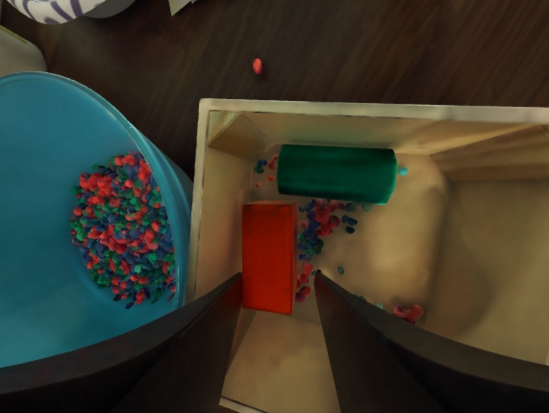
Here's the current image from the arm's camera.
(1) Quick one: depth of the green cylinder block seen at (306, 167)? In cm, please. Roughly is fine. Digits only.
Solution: 10
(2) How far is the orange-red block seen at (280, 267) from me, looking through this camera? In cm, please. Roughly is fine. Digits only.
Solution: 10
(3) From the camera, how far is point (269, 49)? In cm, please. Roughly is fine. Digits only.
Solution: 12
